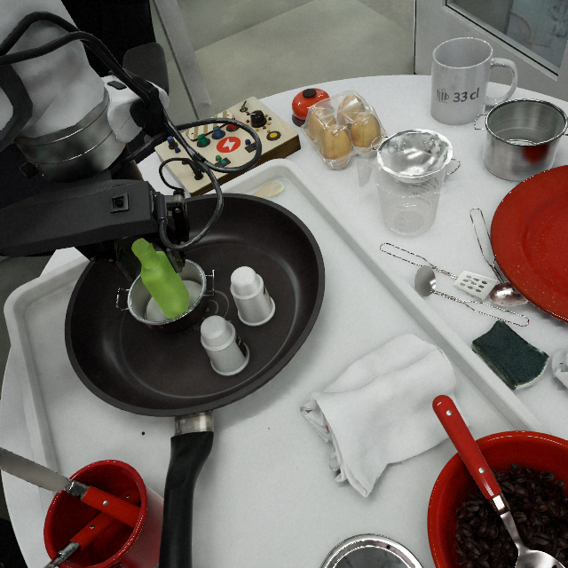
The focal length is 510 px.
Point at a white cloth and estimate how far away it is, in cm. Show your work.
Location: (382, 400)
Opposite edges: (330, 450), (453, 367)
Span in pixels = sqrt((453 - 330)^2 + (450 - 367)^2) = 148 px
True span ≈ 14.0 cm
Depth = focal length * true span / span in pixels = 510 * 14.0 / 148 = 48.2 cm
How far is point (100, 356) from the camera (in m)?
0.606
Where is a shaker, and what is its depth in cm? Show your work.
Location: (219, 338)
Opposite edges: (207, 353), (239, 337)
Span in pixels = sqrt((239 - 207)^2 + (353 - 337)^2) = 36 px
True span ≈ 3.8 cm
Depth = focal length * true span / span in pixels = 510 * 3.8 / 36 = 53.8 cm
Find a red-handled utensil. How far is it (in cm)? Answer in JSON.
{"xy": [456, 424], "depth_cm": 42.5}
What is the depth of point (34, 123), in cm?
38.1
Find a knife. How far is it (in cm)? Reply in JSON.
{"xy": [130, 516], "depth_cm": 46.6}
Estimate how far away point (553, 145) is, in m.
0.635
